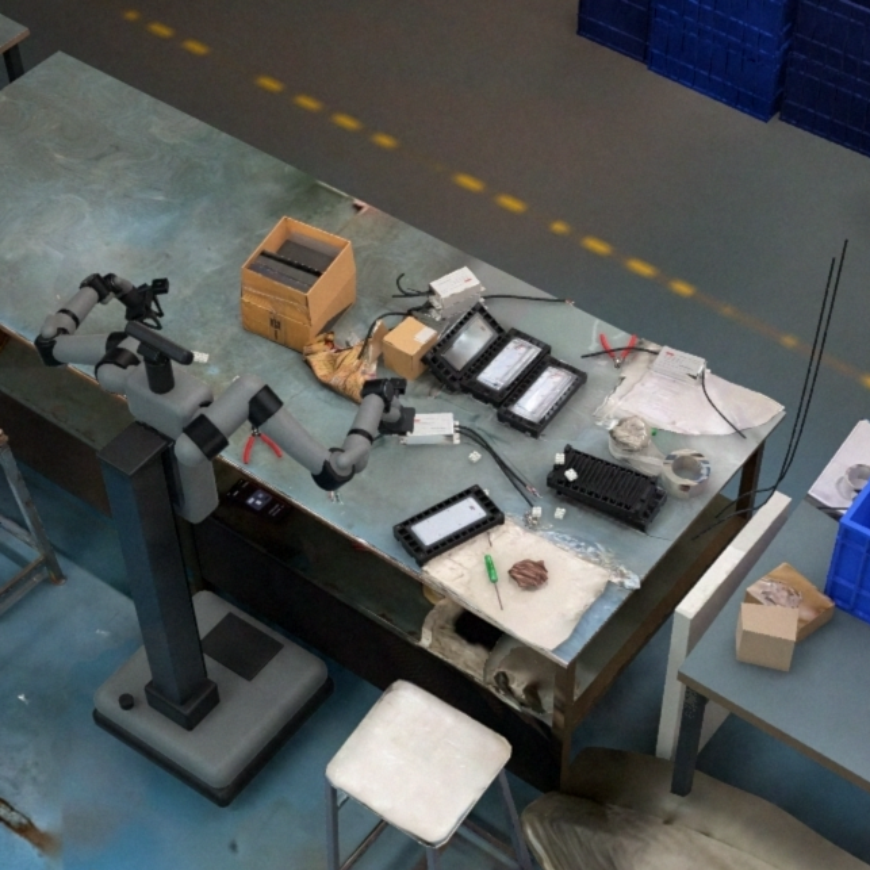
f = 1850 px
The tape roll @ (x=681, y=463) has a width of 0.12 meters.
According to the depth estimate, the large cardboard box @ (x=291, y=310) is 4.89 meters from the camera.
